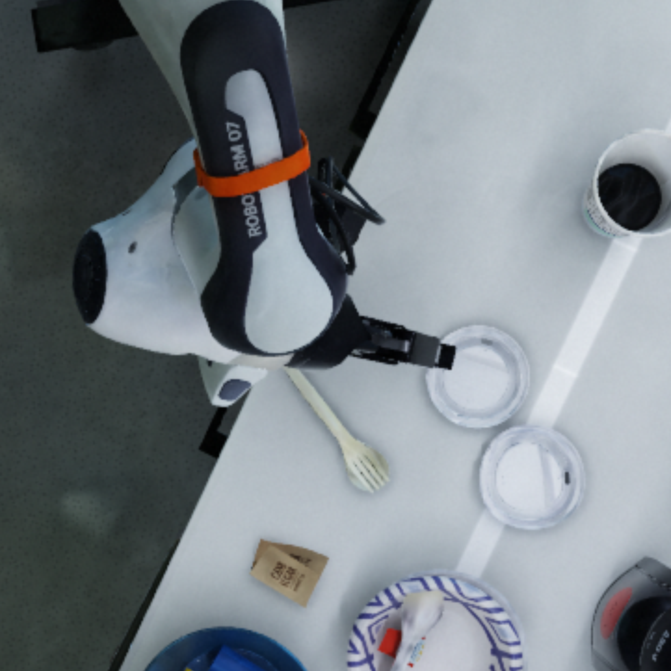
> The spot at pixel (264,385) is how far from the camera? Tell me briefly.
Close to 114.6 cm.
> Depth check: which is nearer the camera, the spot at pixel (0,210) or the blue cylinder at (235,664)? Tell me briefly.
The blue cylinder at (235,664) sits closer.
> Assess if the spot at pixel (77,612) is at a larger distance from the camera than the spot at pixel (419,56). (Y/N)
Y
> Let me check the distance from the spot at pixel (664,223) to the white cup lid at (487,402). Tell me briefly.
Close to 21.9 cm.
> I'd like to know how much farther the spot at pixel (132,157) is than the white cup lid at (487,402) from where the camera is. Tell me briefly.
The spot at pixel (132,157) sits 88.1 cm further back.
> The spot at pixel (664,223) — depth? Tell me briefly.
It's roughly 108.0 cm from the lens.
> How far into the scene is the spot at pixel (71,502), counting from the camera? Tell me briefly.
Close to 199.3 cm.
